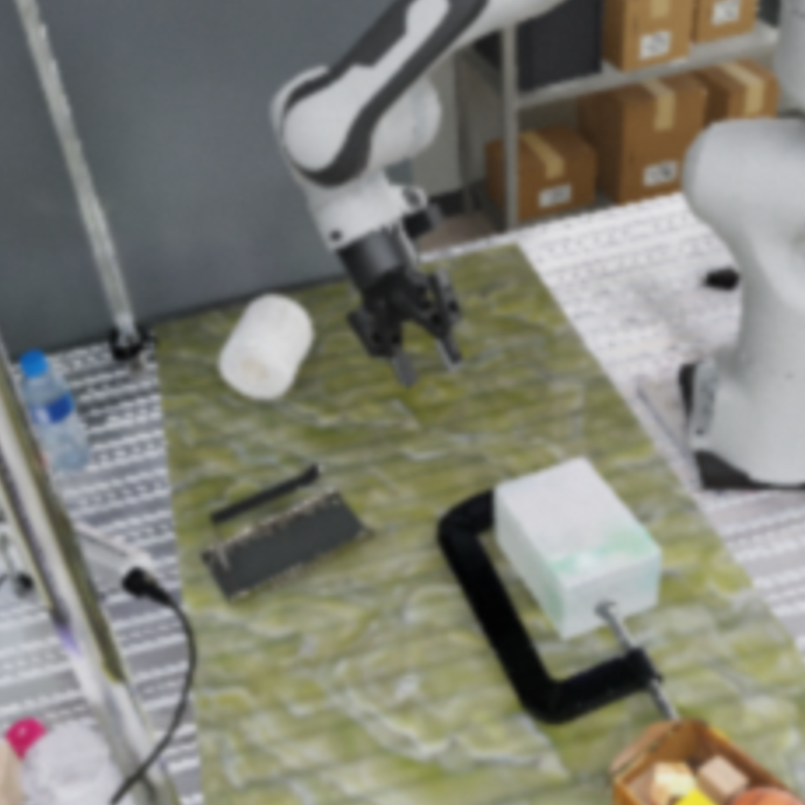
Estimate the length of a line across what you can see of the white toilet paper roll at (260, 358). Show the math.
True size ≈ 14.7 cm
Edges: (242, 395), (289, 301)
Size in pixels = √((289 − 242)² + (395 − 301)²) = 105 px
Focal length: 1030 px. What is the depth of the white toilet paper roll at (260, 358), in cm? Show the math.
Depth = focal length × true size ÷ size in pixels = 1030 × 14.7 ÷ 105 = 144.2 cm
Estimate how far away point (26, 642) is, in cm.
117.7
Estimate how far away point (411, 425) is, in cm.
136.4
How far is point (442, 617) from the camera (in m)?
1.12
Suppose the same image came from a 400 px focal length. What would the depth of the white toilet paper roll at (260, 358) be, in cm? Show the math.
Depth = focal length × true size ÷ size in pixels = 400 × 14.7 ÷ 105 = 56.0 cm
